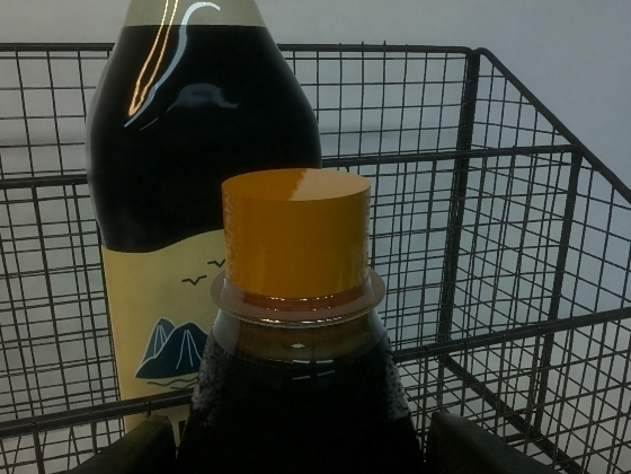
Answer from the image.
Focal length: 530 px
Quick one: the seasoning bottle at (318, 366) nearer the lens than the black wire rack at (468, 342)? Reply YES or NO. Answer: YES
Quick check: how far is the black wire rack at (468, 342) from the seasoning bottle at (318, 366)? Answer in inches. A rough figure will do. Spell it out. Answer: three inches
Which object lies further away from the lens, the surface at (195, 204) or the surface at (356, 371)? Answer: the surface at (195, 204)
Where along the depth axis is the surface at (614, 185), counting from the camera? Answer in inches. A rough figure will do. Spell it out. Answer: nine inches
